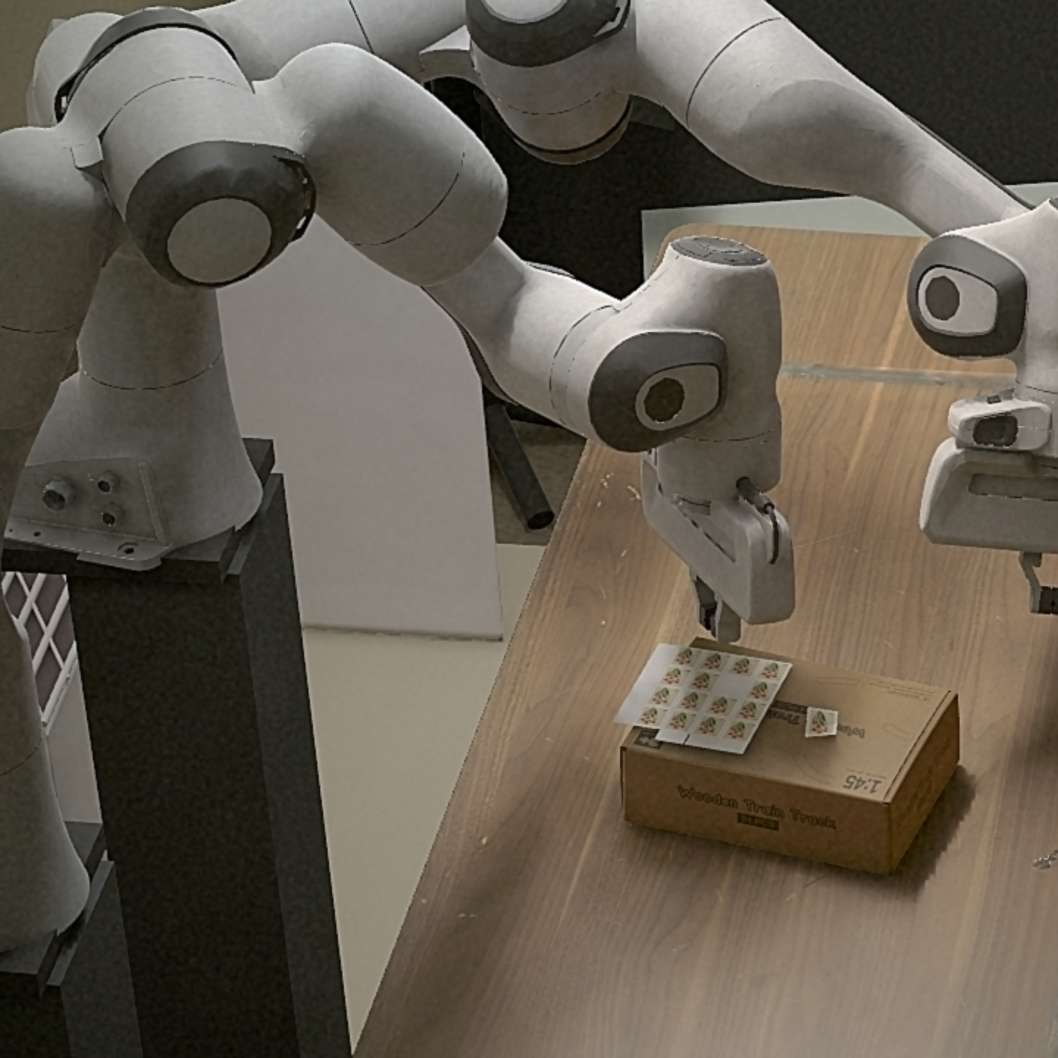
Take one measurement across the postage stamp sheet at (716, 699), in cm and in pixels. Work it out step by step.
True span: about 10.2 cm
Endpoints: (633, 686), (766, 708)
Apparent span = sqrt((766 - 633)^2 + (708 - 686)^2) = 135 px
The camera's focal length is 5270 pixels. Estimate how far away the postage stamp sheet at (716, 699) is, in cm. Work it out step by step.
Distance = focal length * true span / apparent span = 5270 * 10.2 / 135 = 398.2 cm
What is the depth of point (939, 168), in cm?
389.1
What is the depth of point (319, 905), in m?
4.38
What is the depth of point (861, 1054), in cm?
357.4
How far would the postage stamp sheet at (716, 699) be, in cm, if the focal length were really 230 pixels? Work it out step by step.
Distance = focal length * true span / apparent span = 230 * 10.2 / 135 = 17.4 cm
